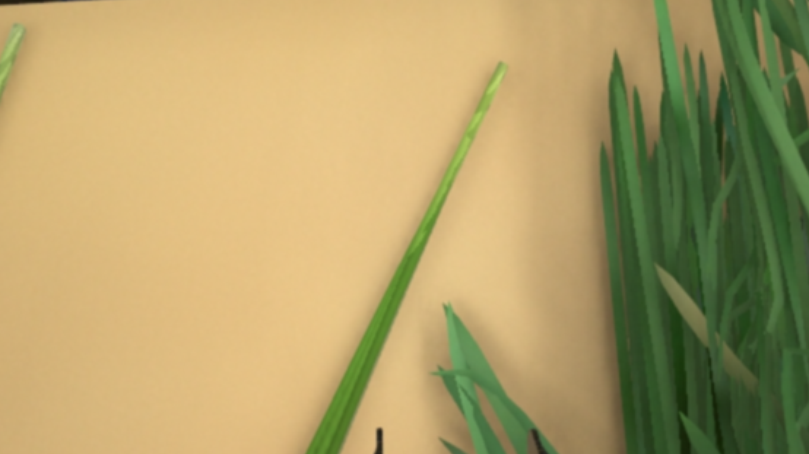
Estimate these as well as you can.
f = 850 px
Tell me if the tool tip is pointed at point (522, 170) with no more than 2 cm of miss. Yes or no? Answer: No
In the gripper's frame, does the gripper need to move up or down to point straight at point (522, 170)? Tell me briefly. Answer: Shift down.
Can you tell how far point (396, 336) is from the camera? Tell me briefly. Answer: It's about 24.6 cm away.
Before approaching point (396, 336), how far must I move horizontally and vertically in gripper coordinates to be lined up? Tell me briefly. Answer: Move 0.5 cm to the left and 6.8 cm down.
